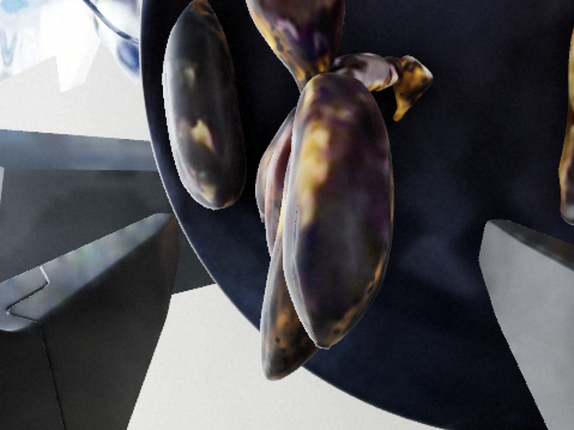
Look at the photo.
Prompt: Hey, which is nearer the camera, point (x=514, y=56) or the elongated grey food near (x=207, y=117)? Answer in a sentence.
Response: In the depth comparison of point (x=514, y=56) and the elongated grey food near (x=207, y=117), the closer one is point (x=514, y=56).

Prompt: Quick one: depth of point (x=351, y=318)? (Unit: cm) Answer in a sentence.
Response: Point (x=351, y=318) appears at a camera distance of 12.8 cm.

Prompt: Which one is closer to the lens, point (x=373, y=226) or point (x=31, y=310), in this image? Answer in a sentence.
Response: Between point (x=373, y=226) and point (x=31, y=310), the one that comes first in depth is point (x=31, y=310).

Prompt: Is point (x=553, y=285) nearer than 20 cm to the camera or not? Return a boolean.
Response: true

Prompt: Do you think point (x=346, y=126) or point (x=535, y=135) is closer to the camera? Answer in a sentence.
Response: From the camera's viewpoint, the closer of point (x=346, y=126) and point (x=535, y=135) is point (x=346, y=126).

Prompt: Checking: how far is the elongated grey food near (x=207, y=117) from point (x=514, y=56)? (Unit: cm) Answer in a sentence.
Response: The direct distance between the elongated grey food near (x=207, y=117) and point (x=514, y=56) works out to 12.4 cm.

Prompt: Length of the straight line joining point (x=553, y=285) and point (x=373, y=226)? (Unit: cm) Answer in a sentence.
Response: Point (x=553, y=285) and point (x=373, y=226) sit about 5.2 cm from each other.

